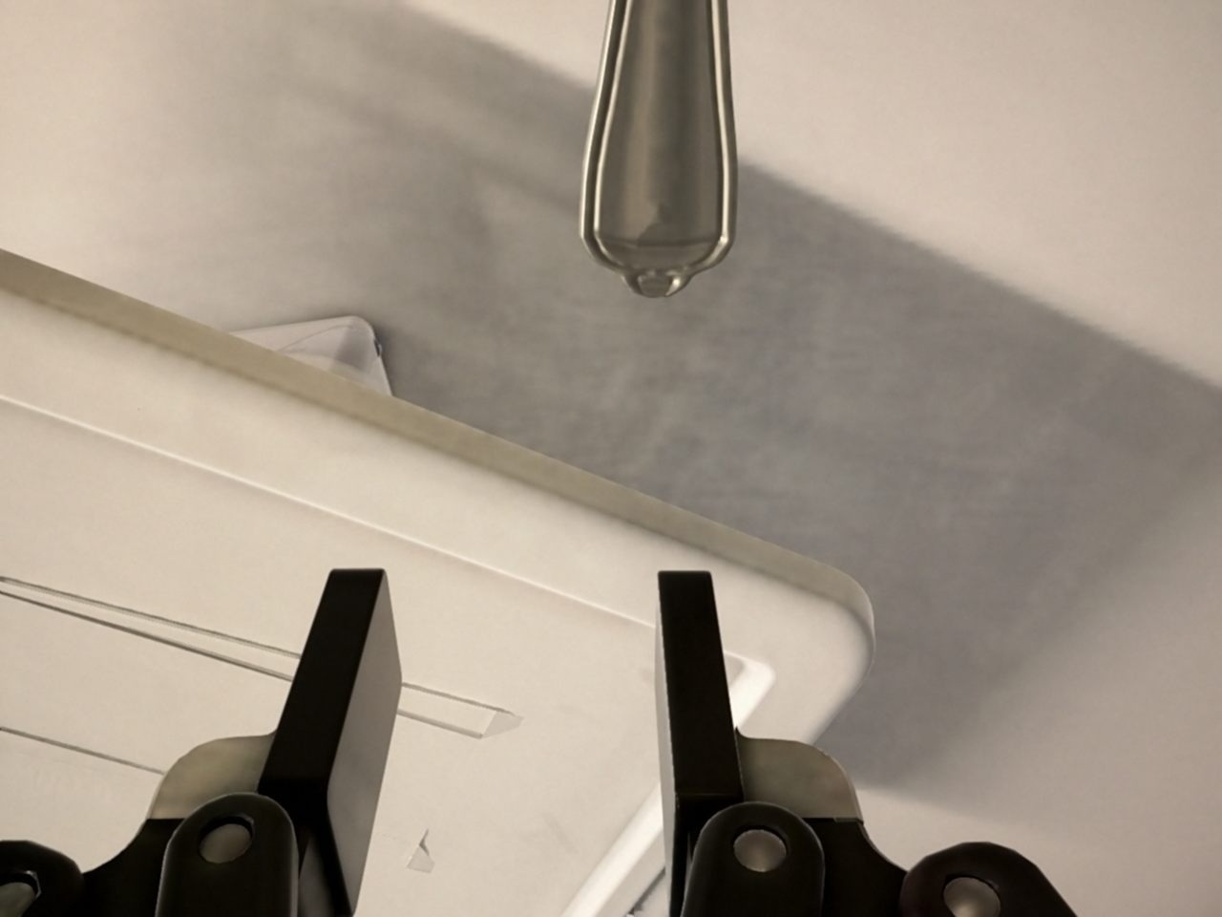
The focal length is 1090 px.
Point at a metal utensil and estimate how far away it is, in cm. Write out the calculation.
Location: (642, 223)
Opposite edges: (584, 149), (736, 149)
Apparent size = 736 - 584 = 152 px
Physical size: about 2.4 cm
Depth = focal length * physical size / apparent size = 1090 * 2.4 / 152 = 17.2 cm
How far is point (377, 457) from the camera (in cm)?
22.5
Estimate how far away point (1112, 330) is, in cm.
35.3
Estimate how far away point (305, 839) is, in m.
0.109
